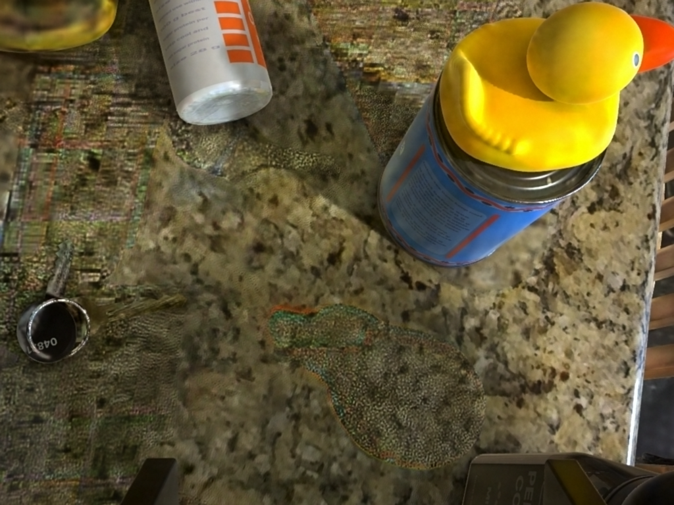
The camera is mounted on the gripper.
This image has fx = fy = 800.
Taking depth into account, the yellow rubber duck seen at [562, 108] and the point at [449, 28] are 18.1 cm apart.
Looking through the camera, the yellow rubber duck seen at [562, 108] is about 29.5 cm away.
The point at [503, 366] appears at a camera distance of 41.3 cm.
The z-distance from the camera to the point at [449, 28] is 45.8 cm.
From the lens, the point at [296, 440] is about 38.7 cm away.
